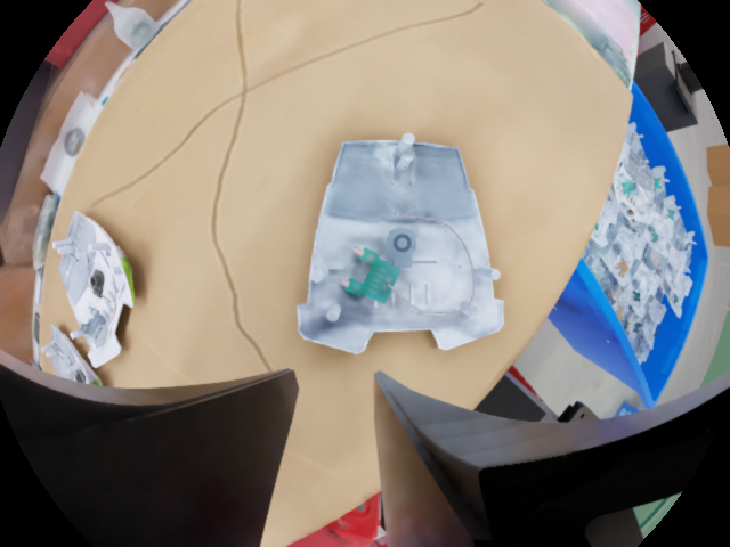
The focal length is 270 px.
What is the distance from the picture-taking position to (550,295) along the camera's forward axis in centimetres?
15.0

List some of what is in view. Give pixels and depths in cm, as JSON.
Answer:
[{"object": "blue crate", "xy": [576, 319], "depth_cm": 36.1}, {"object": "plastic shell", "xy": [78, 252], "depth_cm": 12.7}]

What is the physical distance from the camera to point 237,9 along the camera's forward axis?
11.8 centimetres

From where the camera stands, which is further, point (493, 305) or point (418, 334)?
point (418, 334)

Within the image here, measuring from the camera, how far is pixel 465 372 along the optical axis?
0.504 feet

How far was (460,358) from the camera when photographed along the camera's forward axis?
15.2cm

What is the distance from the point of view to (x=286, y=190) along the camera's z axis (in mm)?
138

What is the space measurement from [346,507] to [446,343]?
0.178 metres

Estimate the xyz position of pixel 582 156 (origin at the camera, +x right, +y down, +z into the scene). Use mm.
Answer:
(165, -89, 140)

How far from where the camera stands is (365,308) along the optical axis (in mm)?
140

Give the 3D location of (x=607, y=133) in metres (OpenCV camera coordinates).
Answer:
(0.210, -0.121, 0.138)

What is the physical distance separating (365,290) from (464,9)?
0.230 metres

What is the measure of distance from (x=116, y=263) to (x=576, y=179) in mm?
334

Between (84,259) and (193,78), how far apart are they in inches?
6.55

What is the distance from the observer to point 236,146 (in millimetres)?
133

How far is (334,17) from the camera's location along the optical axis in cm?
12.4
